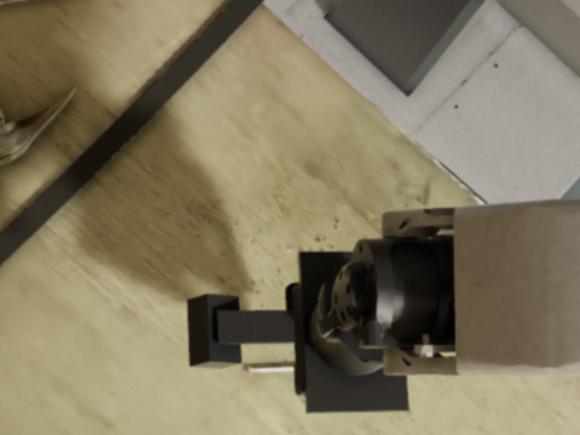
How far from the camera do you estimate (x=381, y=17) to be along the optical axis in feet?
5.79

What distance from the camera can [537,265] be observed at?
918mm

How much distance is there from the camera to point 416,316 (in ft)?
3.20

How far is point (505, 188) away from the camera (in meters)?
1.85

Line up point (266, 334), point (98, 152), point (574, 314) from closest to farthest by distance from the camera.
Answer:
1. point (574, 314)
2. point (266, 334)
3. point (98, 152)

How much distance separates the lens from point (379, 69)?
1863 mm

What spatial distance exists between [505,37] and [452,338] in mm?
961

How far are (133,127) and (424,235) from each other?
0.34 m

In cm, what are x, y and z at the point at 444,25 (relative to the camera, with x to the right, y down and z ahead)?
(14.6, -18.2, 167.8)

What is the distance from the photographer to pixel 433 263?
3.216ft

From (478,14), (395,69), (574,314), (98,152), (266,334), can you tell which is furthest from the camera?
(395,69)

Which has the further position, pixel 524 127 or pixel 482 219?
pixel 524 127

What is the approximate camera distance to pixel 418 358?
976 mm

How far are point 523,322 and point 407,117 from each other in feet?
3.12

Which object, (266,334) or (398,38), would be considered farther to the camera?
(398,38)

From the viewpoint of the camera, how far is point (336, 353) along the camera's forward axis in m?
1.07

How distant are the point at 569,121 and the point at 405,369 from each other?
952 mm

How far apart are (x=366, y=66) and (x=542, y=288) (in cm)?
96.9

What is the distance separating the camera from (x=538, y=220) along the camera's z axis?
3.016ft

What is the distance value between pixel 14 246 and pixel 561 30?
0.81 metres

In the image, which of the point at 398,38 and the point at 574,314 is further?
the point at 398,38

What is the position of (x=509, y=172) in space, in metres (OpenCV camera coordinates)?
(0.230, -0.047, 1.860)

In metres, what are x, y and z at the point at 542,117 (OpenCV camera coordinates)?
(0.267, -0.106, 1.882)
